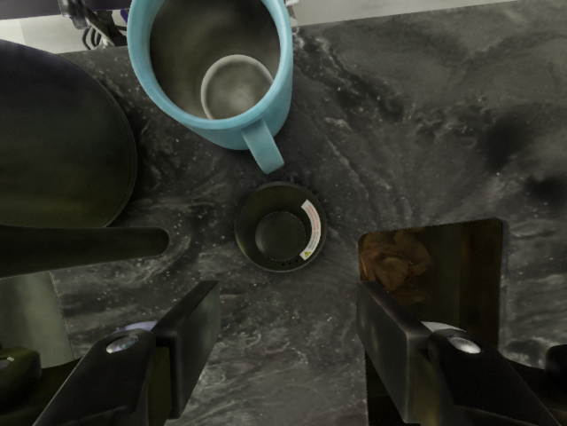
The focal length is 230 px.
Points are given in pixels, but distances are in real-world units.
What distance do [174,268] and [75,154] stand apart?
120 mm

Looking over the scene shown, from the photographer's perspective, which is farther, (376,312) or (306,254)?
(306,254)

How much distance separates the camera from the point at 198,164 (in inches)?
8.02

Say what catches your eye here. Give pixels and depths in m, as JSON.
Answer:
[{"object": "blue mug", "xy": [240, 82], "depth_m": 0.189}]

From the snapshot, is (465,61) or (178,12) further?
(465,61)

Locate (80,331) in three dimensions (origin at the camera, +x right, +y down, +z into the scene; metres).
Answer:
(-0.204, 0.119, 0.228)

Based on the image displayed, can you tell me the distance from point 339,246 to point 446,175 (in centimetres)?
11.5

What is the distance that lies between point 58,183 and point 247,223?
0.406 ft

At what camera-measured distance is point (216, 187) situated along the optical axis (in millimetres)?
207

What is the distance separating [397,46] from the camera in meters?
0.190

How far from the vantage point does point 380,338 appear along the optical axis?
0.066 meters

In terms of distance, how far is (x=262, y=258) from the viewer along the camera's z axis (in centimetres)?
19.8

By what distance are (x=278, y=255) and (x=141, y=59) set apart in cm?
14.0

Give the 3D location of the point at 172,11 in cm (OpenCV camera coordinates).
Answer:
(-6.1, -11.0, 12.4)

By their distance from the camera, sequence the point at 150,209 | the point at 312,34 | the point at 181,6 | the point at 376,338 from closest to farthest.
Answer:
the point at 376,338 → the point at 181,6 → the point at 312,34 → the point at 150,209

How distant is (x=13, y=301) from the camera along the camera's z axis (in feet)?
1.221

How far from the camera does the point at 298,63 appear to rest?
0.191 m

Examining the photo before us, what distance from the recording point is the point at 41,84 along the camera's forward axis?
135mm
